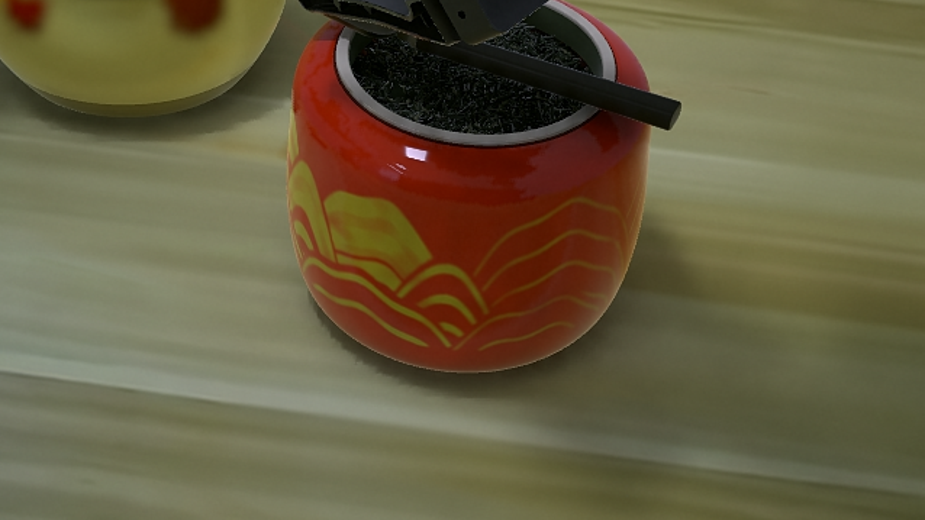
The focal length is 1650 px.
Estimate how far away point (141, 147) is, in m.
0.66
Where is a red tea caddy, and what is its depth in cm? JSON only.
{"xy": [411, 278], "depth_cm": 54.0}
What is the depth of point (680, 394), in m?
0.58
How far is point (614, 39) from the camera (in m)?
0.58
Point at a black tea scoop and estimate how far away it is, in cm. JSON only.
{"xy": [616, 97], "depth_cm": 53.3}
